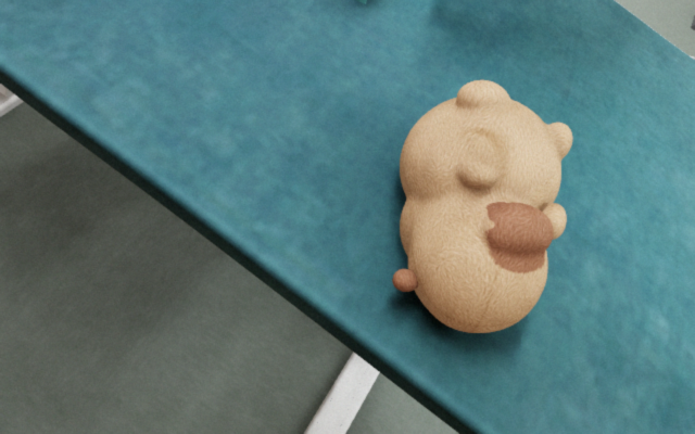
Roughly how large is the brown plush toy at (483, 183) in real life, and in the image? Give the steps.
Real size ≈ 20.4 cm
Edge pixels: (473, 332), (490, 81)
Apparent size = √((490 - 473)² + (332 - 81)²) = 252 px
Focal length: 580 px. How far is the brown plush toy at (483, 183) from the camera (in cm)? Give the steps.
Distance = focal length × real size / apparent size = 580 × 20.4 / 252 = 47.0 cm
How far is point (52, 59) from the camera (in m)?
0.50
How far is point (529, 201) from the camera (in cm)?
47.5
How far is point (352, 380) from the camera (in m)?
1.21
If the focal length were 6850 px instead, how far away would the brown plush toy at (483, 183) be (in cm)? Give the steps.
Distance = focal length × real size / apparent size = 6850 × 20.4 / 252 = 554.5 cm
